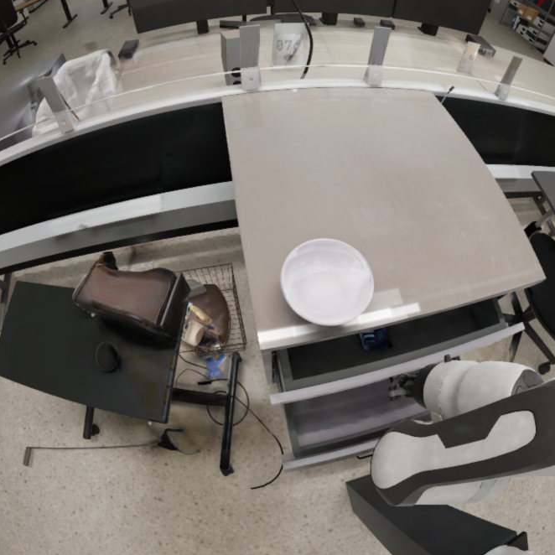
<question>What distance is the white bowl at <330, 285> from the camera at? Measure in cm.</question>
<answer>49.2 centimeters</answer>
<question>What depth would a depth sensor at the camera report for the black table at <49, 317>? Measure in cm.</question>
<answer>72.3 centimeters</answer>
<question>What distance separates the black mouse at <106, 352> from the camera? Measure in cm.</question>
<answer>65.5 centimeters</answer>
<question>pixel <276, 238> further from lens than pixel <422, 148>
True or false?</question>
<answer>False</answer>
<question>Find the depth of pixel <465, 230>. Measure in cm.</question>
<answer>55.4 centimeters</answer>
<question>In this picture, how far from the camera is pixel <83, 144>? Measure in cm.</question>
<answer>76.7 centimeters</answer>
